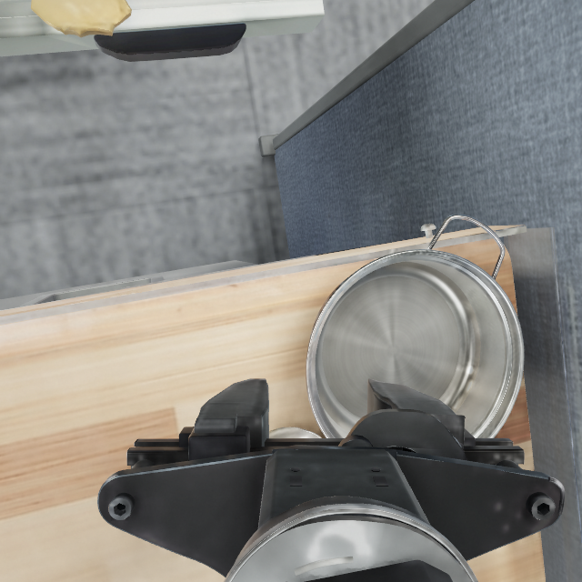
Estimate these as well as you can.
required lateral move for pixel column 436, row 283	Right
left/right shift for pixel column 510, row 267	Right by 10.0 centimeters
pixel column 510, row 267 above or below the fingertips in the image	Above
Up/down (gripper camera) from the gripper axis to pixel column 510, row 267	Up
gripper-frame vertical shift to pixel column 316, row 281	Up by 4.3 centimeters
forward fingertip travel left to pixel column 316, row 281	6.3 centimeters
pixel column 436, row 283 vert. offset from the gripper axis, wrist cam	Up by 4.1 centimeters
